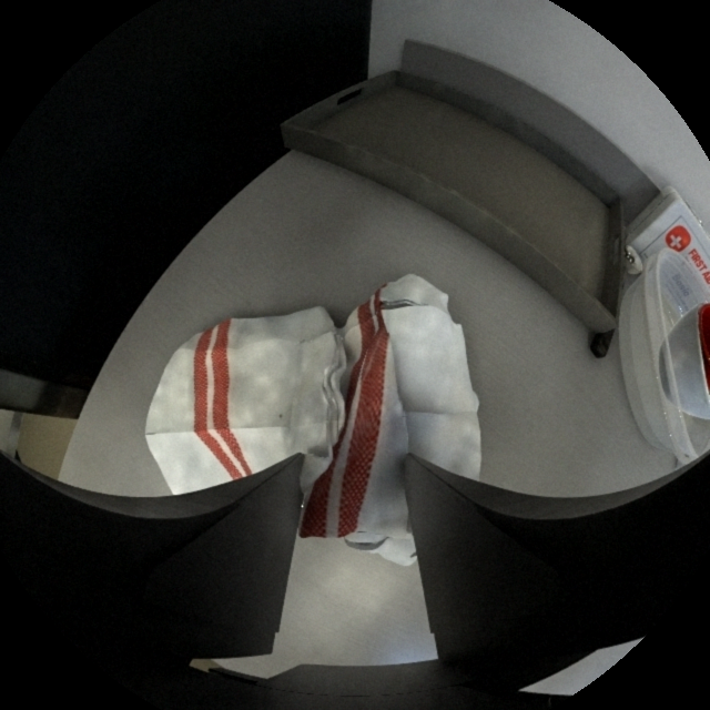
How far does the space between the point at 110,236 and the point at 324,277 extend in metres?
0.24

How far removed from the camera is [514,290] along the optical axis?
225 millimetres

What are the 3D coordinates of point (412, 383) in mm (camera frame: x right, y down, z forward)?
(27, 13, 129)

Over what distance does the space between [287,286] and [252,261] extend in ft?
0.15

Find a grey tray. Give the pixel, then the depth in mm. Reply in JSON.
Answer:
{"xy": [407, 143], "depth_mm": 263}

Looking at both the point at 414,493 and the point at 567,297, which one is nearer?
the point at 414,493

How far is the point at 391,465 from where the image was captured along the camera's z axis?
0.10m

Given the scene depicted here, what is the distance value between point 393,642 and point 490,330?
0.29 meters

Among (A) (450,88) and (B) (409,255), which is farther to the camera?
(A) (450,88)

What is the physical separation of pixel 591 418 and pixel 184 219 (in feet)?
1.66

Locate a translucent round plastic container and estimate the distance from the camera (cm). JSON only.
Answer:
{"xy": [657, 418], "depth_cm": 15.3}

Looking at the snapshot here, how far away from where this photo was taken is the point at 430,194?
0.731ft

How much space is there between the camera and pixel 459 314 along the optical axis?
8.58 inches

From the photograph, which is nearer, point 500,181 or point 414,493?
point 414,493

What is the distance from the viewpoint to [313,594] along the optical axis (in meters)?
0.16

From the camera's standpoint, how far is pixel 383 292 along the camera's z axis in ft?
0.47

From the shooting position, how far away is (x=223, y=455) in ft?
0.45

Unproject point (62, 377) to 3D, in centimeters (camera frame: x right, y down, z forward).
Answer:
(-36.2, 2.8, 20.8)

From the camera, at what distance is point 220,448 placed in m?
0.14
